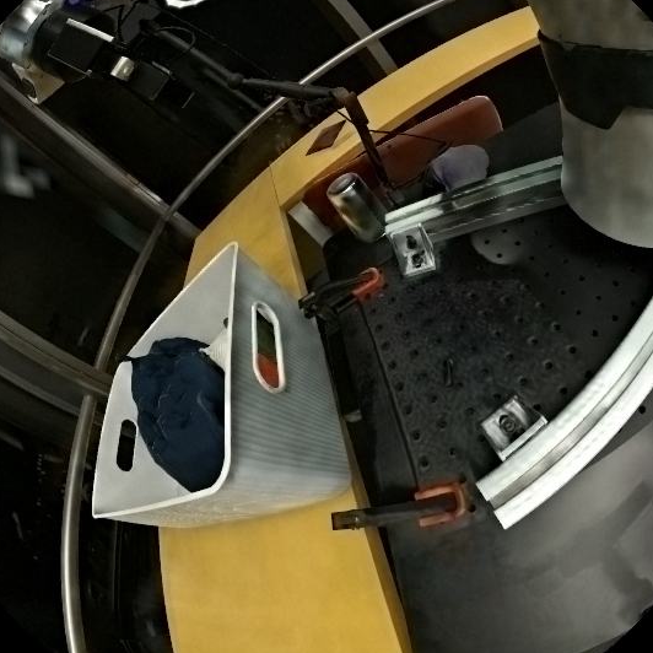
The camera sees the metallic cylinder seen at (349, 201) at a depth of 0.371 meters.
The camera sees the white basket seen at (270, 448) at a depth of 0.211 meters.
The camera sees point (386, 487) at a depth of 0.243 meters.
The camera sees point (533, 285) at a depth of 0.233 meters.
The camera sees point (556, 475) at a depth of 0.129 meters.
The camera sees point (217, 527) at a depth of 0.357 meters.
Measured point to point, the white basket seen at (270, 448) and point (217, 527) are 0.279 meters apart.
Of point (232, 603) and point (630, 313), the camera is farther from point (232, 603).
